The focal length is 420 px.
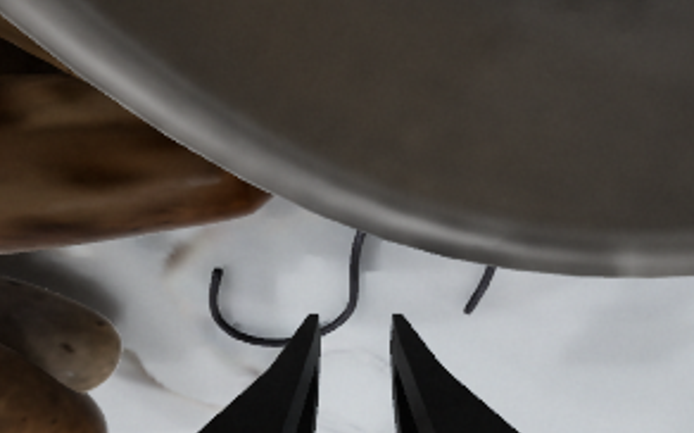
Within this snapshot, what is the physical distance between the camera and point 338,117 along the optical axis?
56 mm

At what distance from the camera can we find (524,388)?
17.9cm

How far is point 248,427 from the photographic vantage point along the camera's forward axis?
0.224ft

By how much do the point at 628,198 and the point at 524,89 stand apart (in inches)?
1.07

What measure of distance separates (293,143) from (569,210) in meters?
0.038

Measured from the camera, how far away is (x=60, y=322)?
0.130 meters

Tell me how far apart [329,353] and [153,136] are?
0.116 meters

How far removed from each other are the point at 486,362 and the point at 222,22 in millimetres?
160

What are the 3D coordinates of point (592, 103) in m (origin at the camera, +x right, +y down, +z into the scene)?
(0.043, -0.019, 0.076)

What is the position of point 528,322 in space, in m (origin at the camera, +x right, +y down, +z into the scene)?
(0.069, 0.041, 0.156)

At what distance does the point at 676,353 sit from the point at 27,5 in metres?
0.217

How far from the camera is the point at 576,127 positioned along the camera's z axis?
0.234ft

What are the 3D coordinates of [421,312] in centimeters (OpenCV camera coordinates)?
(2.8, 3.7, 15.4)

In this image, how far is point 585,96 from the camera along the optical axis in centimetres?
7.7

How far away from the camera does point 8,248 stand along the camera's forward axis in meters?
0.081

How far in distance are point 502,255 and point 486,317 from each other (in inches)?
4.27

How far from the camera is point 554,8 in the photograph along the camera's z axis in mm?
88

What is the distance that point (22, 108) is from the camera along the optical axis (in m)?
0.073
